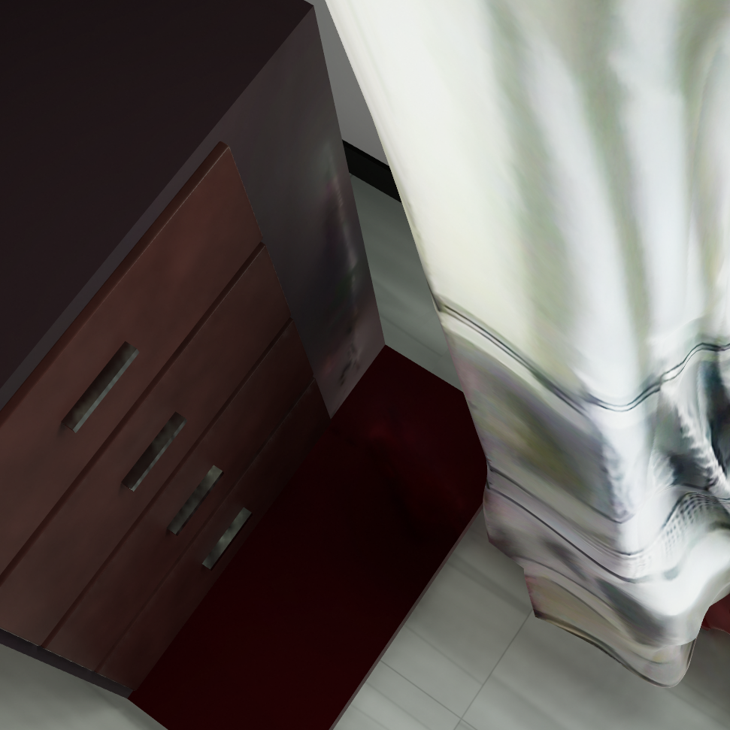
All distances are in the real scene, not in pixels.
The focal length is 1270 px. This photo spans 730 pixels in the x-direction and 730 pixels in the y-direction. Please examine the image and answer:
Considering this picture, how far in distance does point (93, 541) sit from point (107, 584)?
151 millimetres

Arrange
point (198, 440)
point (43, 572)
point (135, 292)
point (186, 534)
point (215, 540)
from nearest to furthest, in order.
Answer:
point (135, 292) < point (43, 572) < point (198, 440) < point (186, 534) < point (215, 540)

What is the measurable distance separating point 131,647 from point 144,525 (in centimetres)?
33.7

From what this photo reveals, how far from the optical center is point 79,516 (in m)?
1.652

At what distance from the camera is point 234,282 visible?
66.35 inches

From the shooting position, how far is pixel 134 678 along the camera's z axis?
2.202m

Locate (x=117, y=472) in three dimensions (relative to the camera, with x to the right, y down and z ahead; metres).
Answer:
(-0.327, 0.142, 1.682)

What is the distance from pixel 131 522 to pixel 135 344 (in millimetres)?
383

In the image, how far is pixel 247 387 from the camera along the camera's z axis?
1.923 m

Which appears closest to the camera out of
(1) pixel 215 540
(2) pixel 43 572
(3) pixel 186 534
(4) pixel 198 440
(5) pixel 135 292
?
(5) pixel 135 292

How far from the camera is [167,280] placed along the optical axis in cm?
151.1

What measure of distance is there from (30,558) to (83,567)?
165mm

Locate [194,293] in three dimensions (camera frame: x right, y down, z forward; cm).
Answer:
(-21.4, -9.0, 159.2)

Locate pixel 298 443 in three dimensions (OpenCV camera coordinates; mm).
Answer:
(-119, 142, 2289)

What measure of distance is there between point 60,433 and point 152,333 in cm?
16.7

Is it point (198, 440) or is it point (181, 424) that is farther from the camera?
point (198, 440)

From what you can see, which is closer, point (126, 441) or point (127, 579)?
point (126, 441)

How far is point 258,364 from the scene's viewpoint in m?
1.917

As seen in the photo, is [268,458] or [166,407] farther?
[268,458]

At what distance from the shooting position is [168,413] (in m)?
1.723

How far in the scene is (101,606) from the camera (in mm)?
1887

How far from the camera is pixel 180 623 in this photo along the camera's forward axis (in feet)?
7.397

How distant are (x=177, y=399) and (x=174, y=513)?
0.287 m
